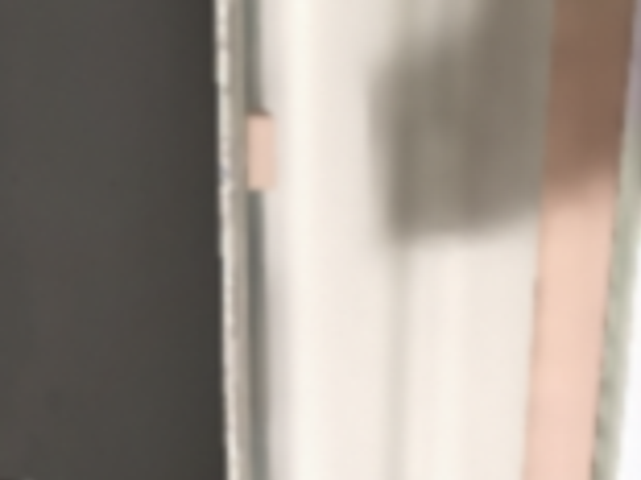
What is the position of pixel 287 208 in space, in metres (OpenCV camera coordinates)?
(-0.004, -0.004, 0.199)

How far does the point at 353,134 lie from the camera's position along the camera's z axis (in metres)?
0.192

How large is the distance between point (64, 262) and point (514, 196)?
0.073 meters

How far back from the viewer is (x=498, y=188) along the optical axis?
194 mm

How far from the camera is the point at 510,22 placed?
0.184 metres

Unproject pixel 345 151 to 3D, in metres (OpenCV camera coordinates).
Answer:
(0.003, -0.010, 0.193)

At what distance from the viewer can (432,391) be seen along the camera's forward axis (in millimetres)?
211

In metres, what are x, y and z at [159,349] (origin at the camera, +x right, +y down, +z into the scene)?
(-0.023, 0.016, 0.243)

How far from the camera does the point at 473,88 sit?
0.188 m

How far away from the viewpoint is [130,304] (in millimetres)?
239

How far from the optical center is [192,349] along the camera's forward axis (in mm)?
242

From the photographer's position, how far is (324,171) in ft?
0.640

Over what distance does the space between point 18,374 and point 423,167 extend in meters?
0.080

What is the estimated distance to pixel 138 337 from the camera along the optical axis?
24.2cm

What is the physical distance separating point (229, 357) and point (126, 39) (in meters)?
0.045
